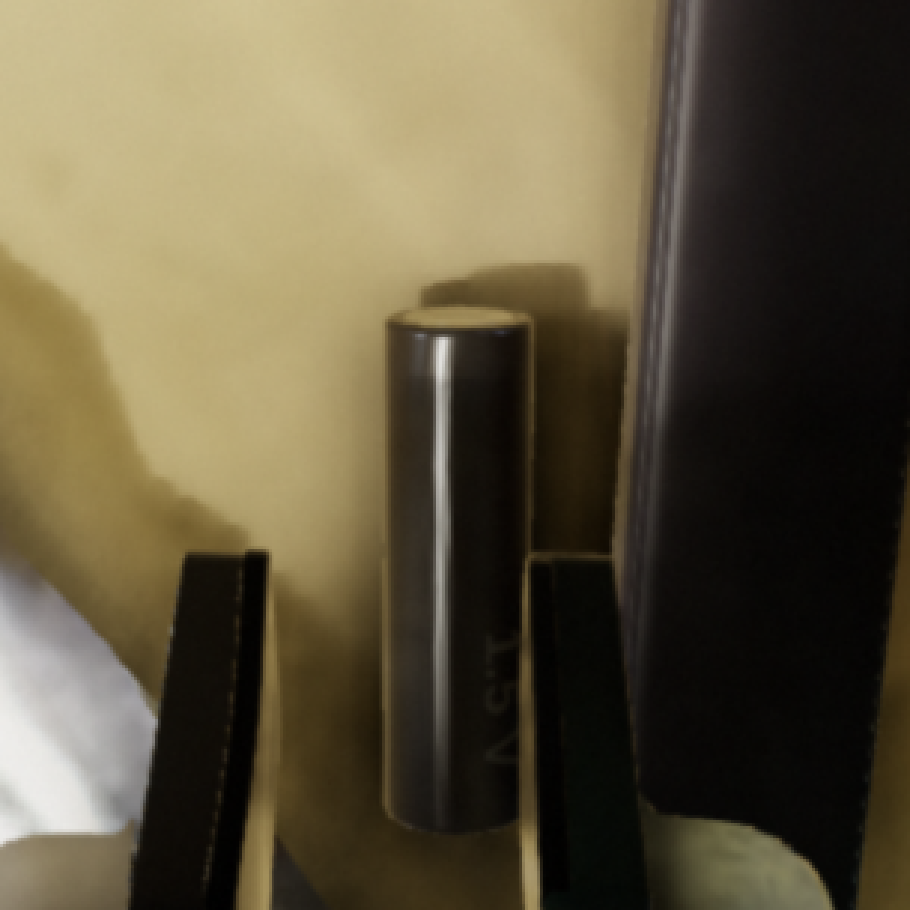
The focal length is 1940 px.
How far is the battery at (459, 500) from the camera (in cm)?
18.4
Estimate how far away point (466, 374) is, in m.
0.177
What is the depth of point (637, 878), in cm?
12.4
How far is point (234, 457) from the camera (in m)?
0.191
